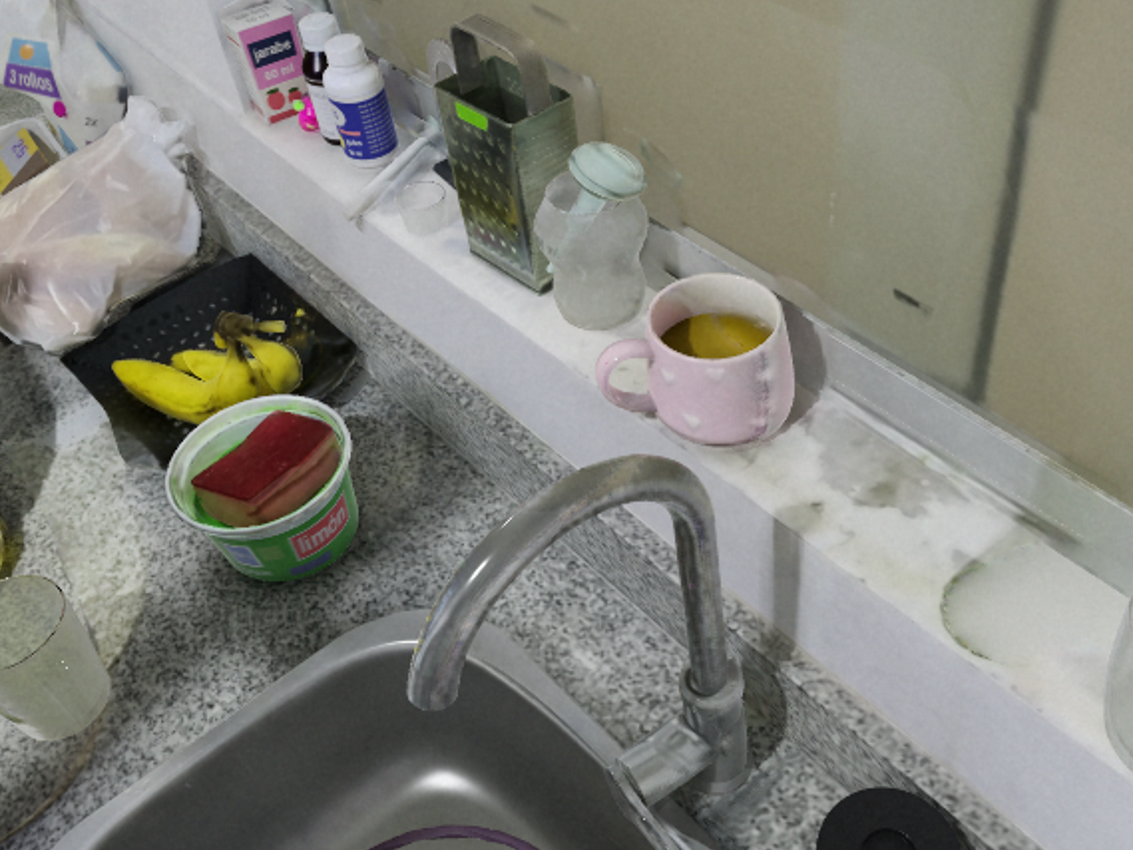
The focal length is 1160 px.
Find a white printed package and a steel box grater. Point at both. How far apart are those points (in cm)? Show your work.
White printed package: pixel (84, 90), depth ≈ 127.3 cm
Steel box grater: pixel (492, 178), depth ≈ 84.2 cm
Offset in the image plane ≈ 53.8 cm
Depth offset = 127.3 - 84.2 = 43.1 cm
Total distance = sqrt(offset in the image plane^2 + depth offset^2) = sqrt(53.8^2 + 43.1^2) = 68.9 cm
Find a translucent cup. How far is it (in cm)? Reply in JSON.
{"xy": [0, 661], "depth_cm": 86.2}
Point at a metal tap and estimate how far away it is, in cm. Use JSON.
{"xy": [703, 757], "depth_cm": 76.6}
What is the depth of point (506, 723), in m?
0.926
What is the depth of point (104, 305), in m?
1.122
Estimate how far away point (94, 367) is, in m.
1.119
